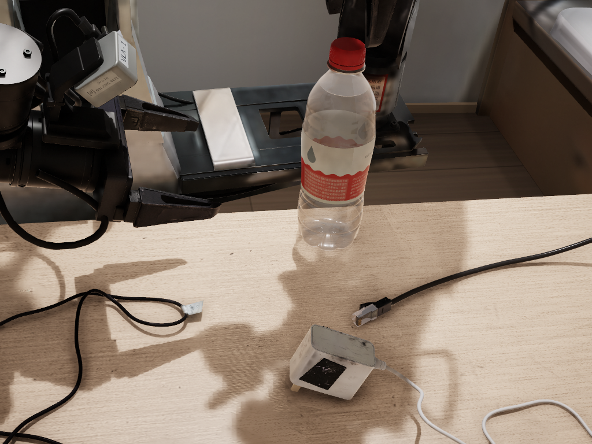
What's the depth of the ethernet plug at pixel 363,317 in this frame? I need it in cm. Answer: 67.8 centimeters.
Distance between the clear water bottle at pixel 340,172 and the ethernet plug at pixel 363,317 please
I need it in cm. Answer: 13.1 centimeters.
How far from the black usb cable at pixel 189,309 is the white adapter cord at pixel 572,410? I need it in cm. Answer: 32.8 centimeters.
